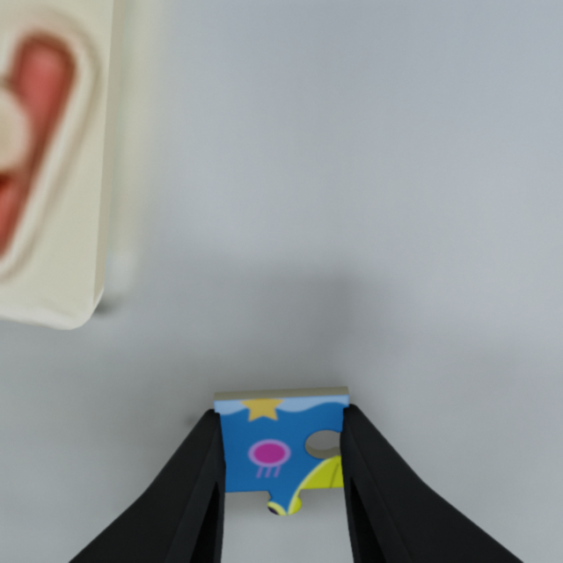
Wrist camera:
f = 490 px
- As seen in the photo, which lies farther from the camera: the point at column 434, row 511 or the point at column 260, row 404?
- The point at column 260, row 404.
- Is it the case that the point at column 348, row 403 lies farther from the camera than the point at column 169, row 507? Write 1 for yes and 0 for no.
- 1
- The point at column 267, row 502 and the point at column 359, row 454: which of them is farther from the lens?
- The point at column 267, row 502.
- How far away from the viewer does the point at column 120, row 28 sit? A rough figure will do. Write numbers in words.
- Seven centimetres.
- Give the 3D distance separating the point at column 348, row 403 and the point at column 120, row 28. A rough figure will do. Write numbers in words.
- Eight centimetres.
- How far does the point at column 434, row 511 sit from the point at column 260, row 404? A rough figure will do. Write numbers in words.
- Four centimetres.
